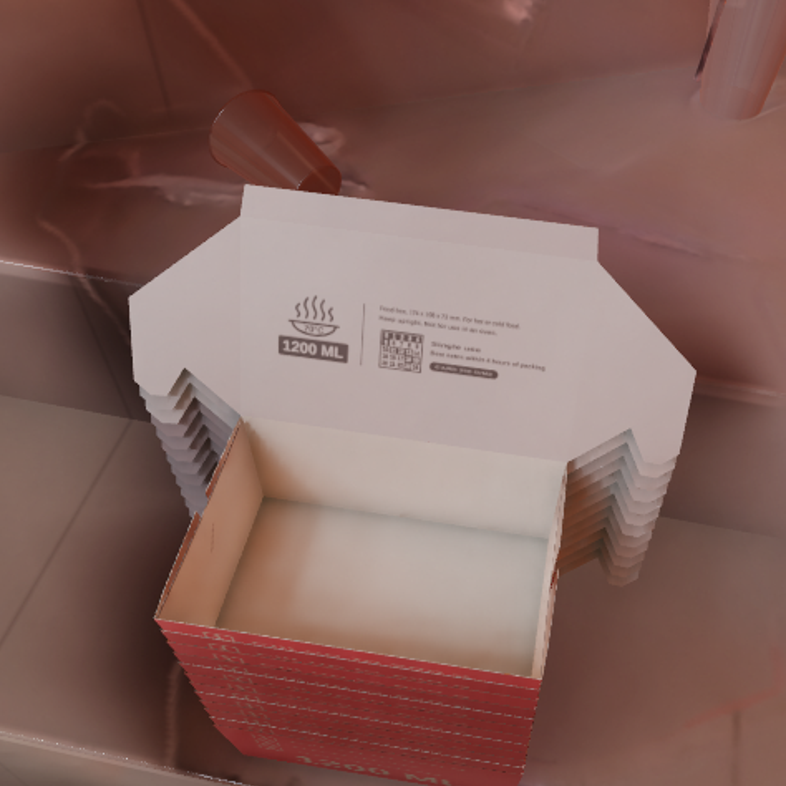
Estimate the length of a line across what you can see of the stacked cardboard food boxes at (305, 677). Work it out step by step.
Actual size ≈ 17.6 cm
Opposite edges: (176, 656), (533, 714)
Size in pixels = sqrt((533 - 176)^2 + (714 - 656)^2) = 362 px
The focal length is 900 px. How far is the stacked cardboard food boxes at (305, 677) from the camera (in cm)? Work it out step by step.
Distance = focal length * actual size / size in pixels = 900 * 17.6 / 362 = 43.8 cm
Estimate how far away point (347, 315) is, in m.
0.452
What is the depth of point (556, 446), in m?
0.466
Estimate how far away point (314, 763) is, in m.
0.550
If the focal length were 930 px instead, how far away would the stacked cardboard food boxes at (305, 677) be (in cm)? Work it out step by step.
Distance = focal length * actual size / size in pixels = 930 * 17.6 / 362 = 45.2 cm
